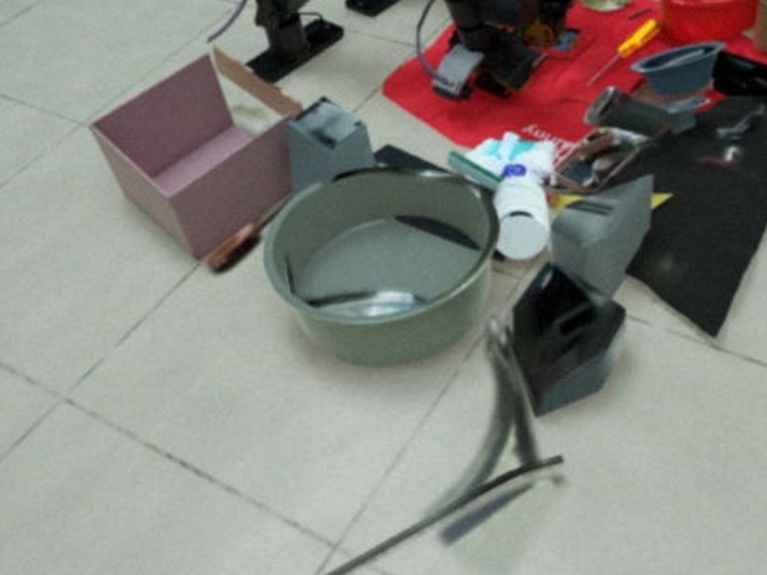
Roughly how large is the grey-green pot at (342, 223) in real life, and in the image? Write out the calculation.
Physical span: about 26.0 cm
Edge pixels: (263, 266), (490, 266)
Span in pixels = 490 - 263 = 227 px
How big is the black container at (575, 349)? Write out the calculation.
Physical span: about 14.6 cm
Edge pixels: (526, 392), (597, 288)
Span in pixels = sqrt((597 - 526)^2 + (392 - 288)^2) = 126 px
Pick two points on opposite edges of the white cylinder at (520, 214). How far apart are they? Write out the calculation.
Physical span: about 10.9 cm
Edge pixels: (516, 175), (525, 258)
Span in pixels = sqrt((525 - 516)^2 + (258 - 175)^2) = 83 px
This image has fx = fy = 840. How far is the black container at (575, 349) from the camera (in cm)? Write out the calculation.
Distance from the camera = focal length * physical span / span in pixels = 840 * 14.6 / 126 = 97.3 cm
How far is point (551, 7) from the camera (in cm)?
126.7
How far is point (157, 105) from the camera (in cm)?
118.7
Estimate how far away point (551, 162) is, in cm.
117.2
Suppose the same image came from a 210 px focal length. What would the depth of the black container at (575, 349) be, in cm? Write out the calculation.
Distance from the camera = focal length * physical span / span in pixels = 210 * 14.6 / 126 = 24.3 cm
